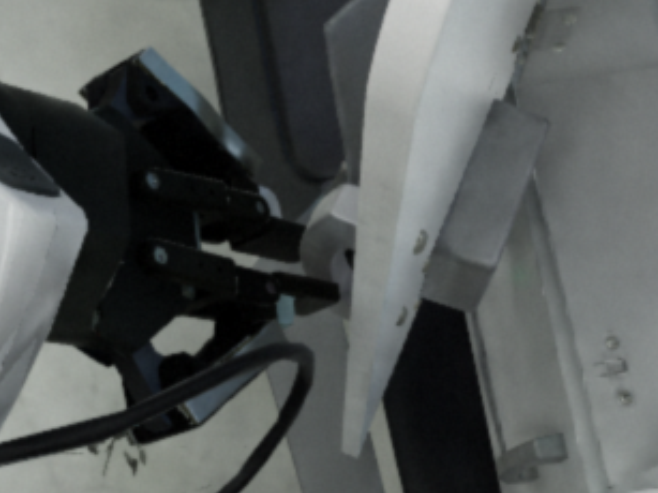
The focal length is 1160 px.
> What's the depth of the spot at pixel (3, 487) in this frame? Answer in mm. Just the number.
1438
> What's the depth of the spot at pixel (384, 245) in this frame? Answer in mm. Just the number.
281
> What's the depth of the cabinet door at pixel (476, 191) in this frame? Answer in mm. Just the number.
551
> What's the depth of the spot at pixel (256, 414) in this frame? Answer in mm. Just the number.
1464
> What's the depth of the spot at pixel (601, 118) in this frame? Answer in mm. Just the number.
707
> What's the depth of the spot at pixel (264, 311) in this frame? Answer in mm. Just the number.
406
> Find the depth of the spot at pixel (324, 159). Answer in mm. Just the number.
1247
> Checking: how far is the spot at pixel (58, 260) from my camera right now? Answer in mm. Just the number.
246
